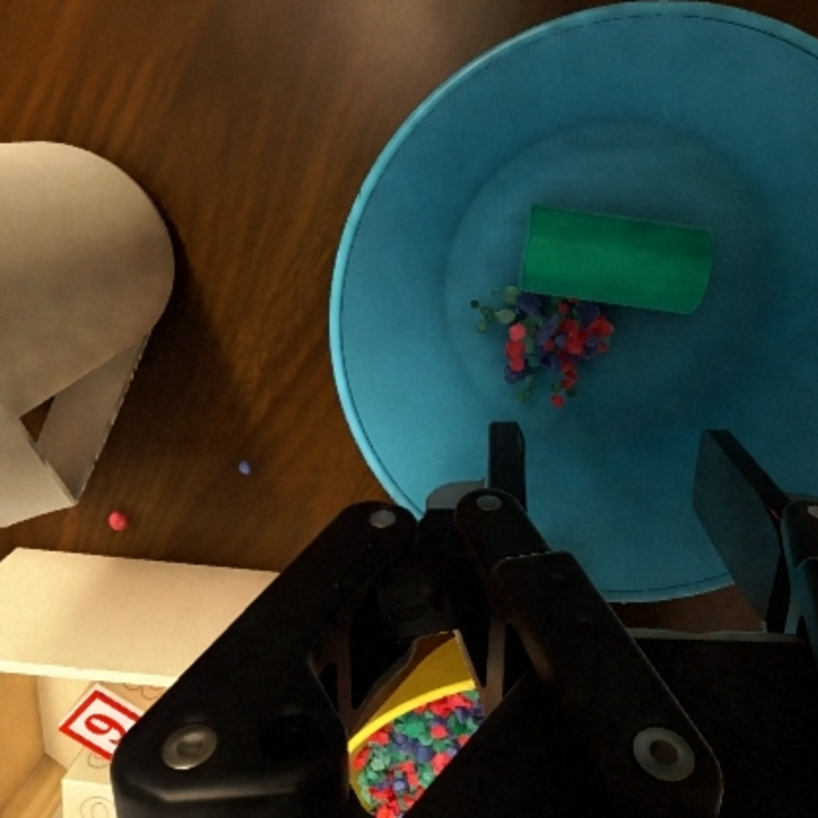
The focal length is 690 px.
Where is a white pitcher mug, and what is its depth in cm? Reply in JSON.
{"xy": [61, 240], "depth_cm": 18.8}
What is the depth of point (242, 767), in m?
0.070
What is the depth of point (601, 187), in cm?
24.4
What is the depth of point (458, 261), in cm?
25.0
